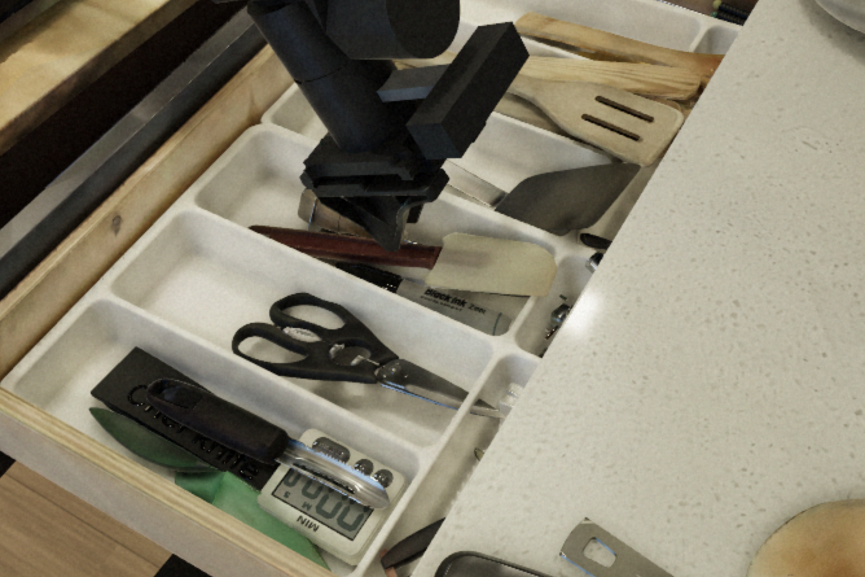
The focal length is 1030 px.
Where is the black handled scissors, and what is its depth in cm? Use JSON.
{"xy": [317, 357], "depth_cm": 68.9}
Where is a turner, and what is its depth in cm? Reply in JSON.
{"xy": [561, 200], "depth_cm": 76.0}
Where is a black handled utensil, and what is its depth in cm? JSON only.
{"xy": [193, 402], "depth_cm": 68.0}
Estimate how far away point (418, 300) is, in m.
0.736
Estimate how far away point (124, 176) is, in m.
0.730
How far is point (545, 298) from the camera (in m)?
0.715
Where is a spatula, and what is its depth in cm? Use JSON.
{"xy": [525, 270], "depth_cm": 71.4}
